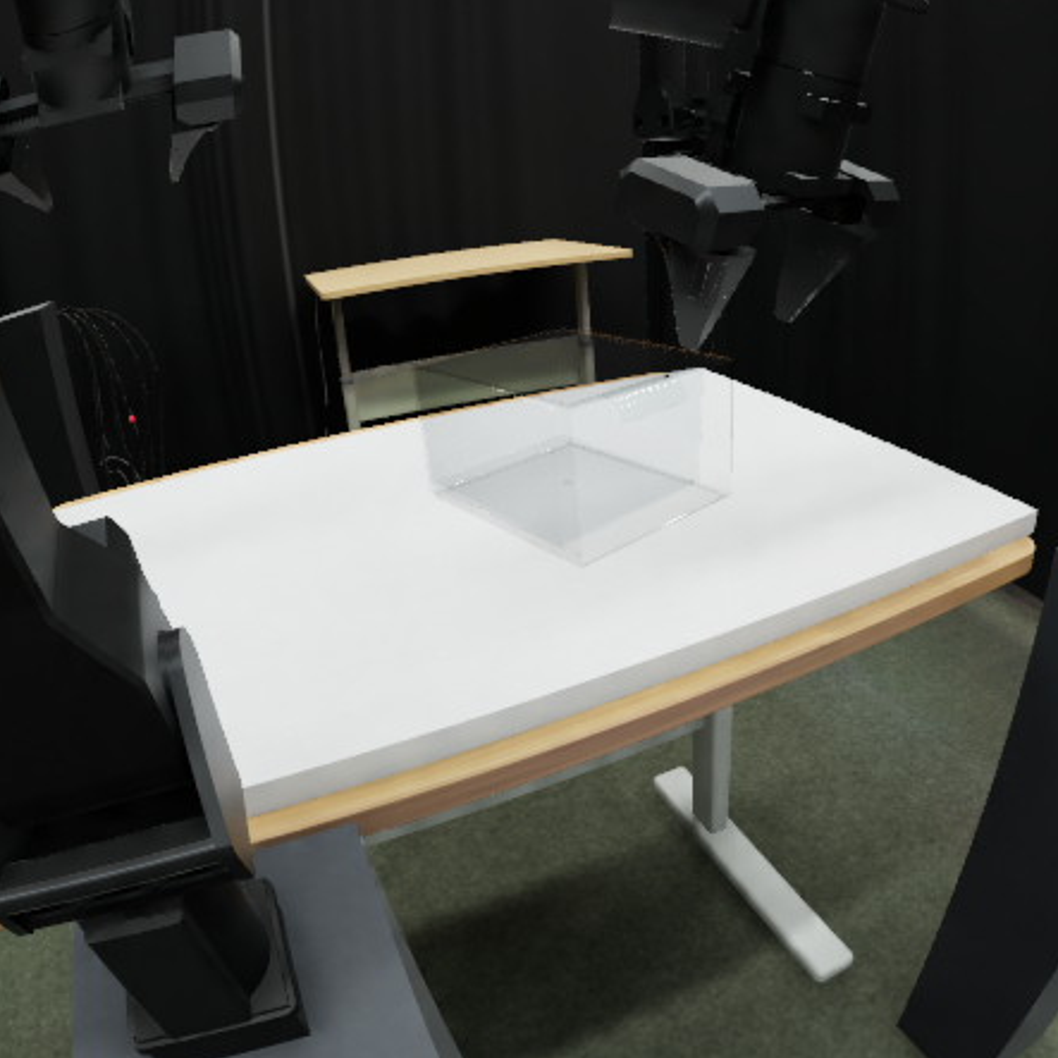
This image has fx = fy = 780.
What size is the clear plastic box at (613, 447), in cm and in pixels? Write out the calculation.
Real size ≈ 24.0 cm
Edges: (422, 447), (732, 447)
Size in pixels = 732 − 422 = 310 px
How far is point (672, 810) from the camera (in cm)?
119.2
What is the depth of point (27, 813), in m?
0.162
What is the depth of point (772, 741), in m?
1.330
